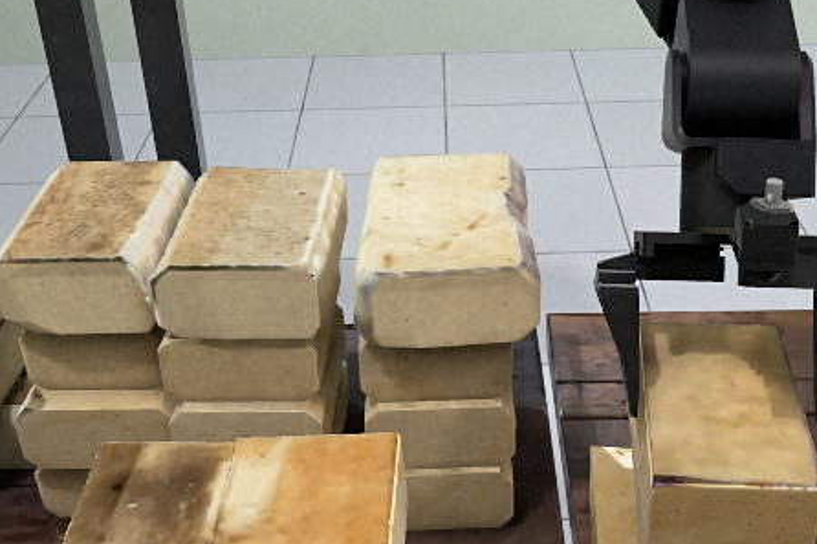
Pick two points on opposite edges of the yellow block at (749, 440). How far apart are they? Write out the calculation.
Actual size ≈ 9.1 cm
Opposite edges: (637, 437), (813, 442)
Apparent size = √((813 − 637)² + (442 − 437)²) = 176 px
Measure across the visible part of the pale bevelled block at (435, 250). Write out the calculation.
Actual size ≈ 10.5 cm
Opposite edges: (357, 252), (534, 248)
Apparent size = √((534 − 357)² + (252 − 248)²) = 177 px
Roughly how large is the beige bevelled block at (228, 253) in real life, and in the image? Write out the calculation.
Actual size ≈ 10.5 cm
Opposite edges: (165, 252), (340, 255)
Apparent size = √((340 − 165)² + (255 − 252)²) = 175 px
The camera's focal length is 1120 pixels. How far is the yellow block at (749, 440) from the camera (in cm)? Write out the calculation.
Distance from the camera = focal length × actual size / apparent size = 1120 × 9.1 / 176 = 57.9 cm
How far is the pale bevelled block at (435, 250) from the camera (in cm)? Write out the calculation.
Distance from the camera = focal length × actual size / apparent size = 1120 × 10.5 / 177 = 66.4 cm
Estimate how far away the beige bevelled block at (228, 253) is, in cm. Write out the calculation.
Distance from the camera = focal length × actual size / apparent size = 1120 × 10.5 / 175 = 67.2 cm
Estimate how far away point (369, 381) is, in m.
0.673
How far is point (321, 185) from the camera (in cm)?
71.6
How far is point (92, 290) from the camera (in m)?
0.652
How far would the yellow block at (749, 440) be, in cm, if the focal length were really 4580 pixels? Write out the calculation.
Distance from the camera = focal length × actual size / apparent size = 4580 × 9.1 / 176 = 236.8 cm
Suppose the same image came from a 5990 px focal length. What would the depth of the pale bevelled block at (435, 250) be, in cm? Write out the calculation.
Distance from the camera = focal length × actual size / apparent size = 5990 × 10.5 / 177 = 355.3 cm
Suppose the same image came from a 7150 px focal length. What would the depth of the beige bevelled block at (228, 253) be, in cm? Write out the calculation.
Distance from the camera = focal length × actual size / apparent size = 7150 × 10.5 / 175 = 429.0 cm
